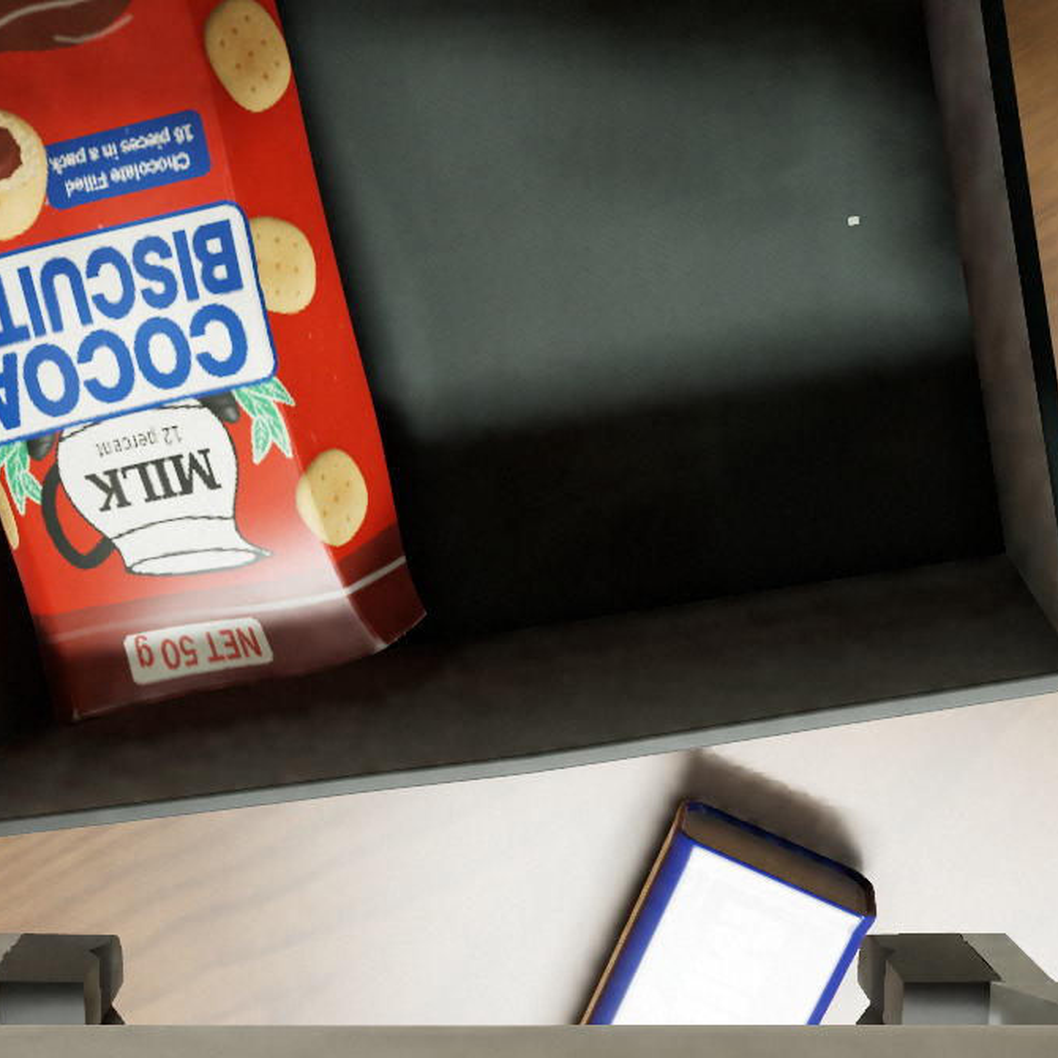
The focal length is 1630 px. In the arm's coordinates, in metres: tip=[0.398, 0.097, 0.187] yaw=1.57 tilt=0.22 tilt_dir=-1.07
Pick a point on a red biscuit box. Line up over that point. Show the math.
Red biscuit box: pixel (275, 545)
Going straight down, the gripper lands at: (627, 640)
Error right in the picture ~ -0.056 m
Error up in the picture ~ 0.027 m
Picture right, in the arm's axes = (cos(yaw), sin(yaw)) = (cos(1.57), sin(1.57)) = (0.001, 1.000)
Picture up, in the arm's axes = (-sin(yaw), cos(yaw)) = (-1.000, 0.001)
Move = error right * picture right + error up * picture up = -0.056 * (0.001, 1.000) + 0.027 * (-1.000, 0.001) = (-0.027, -0.056) m
Goal = tip + move = (0.398, 0.097) + (-0.027, -0.056) = (0.371, 0.041) m
Length of the move = sqrt((-0.027)**2 + (-0.056)**2) = 0.062 m
Lined up before the move (within 0.02 m)? 0.062 >= 0.02, so no
